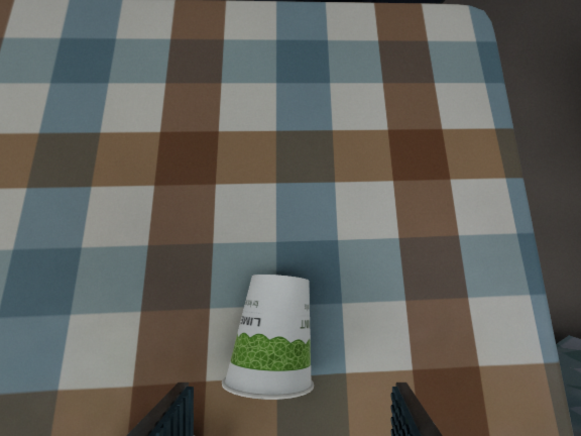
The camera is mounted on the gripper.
Q1. Which vertical adjustment, up or down in the camera picture, aims the jaws straight at the surface at 349,42?
A1. Up.

Q2. Estimate how much forward motion is left before the fingertips draw even with the white green paper cup near 282,364. Answer in centimeters.
A2. 5.4 cm.

Q3. Tell me the sideways offset of the white green paper cup near 282,364 relative to the end effector. Answer in centimeters.
A3. Left by 1.3 cm.

